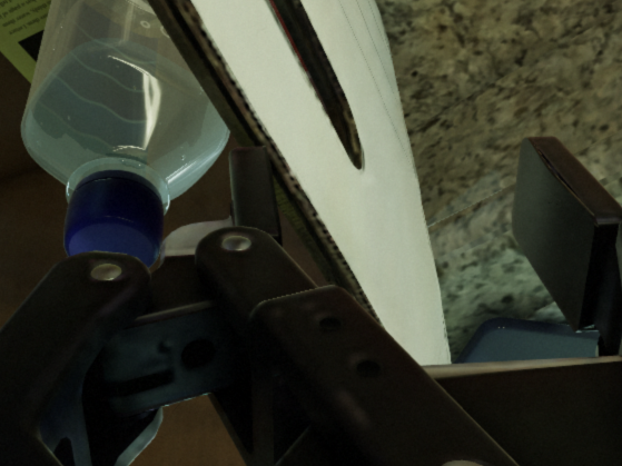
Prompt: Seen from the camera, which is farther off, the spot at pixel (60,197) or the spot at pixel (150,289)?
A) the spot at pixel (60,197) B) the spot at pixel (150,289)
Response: A) the spot at pixel (60,197)

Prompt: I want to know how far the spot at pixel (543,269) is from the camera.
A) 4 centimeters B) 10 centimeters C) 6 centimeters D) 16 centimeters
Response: D) 16 centimeters

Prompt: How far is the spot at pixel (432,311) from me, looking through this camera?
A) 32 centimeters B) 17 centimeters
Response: A) 32 centimeters

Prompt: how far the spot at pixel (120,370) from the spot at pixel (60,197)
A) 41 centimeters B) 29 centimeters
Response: A) 41 centimeters

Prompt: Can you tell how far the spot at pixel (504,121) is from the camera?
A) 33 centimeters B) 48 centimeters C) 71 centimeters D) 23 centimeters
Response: B) 48 centimeters

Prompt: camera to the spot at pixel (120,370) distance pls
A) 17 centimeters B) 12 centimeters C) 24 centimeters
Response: B) 12 centimeters

